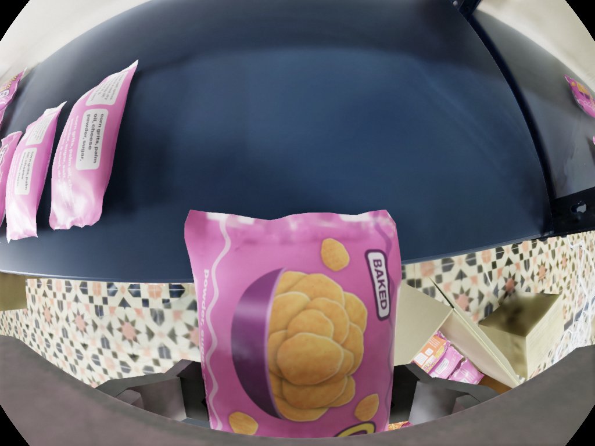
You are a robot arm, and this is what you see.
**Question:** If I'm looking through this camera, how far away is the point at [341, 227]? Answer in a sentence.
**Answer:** From the lens, the point at [341, 227] is about 7.6 cm away.

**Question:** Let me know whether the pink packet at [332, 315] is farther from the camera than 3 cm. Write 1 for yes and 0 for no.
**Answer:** 1

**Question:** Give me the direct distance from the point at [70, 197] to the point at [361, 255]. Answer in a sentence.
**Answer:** distance from the point at [70, 197] to the point at [361, 255] is roughly 17.8 cm

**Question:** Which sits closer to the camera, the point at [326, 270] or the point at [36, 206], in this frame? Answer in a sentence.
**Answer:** In this photo, of the point at [326, 270] and the point at [36, 206], the one closer to the camera is the point at [326, 270].

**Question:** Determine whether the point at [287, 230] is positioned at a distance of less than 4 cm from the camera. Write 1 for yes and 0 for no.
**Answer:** 0

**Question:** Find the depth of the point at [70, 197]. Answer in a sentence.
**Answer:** The point at [70, 197] is at a depth of 10.9 cm.

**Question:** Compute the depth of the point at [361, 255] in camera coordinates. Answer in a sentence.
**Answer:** From where the picture was taken, the point at [361, 255] is about 7.1 cm away.

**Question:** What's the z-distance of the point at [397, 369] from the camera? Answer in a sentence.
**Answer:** The range from the camera to the point at [397, 369] is 7.1 cm.

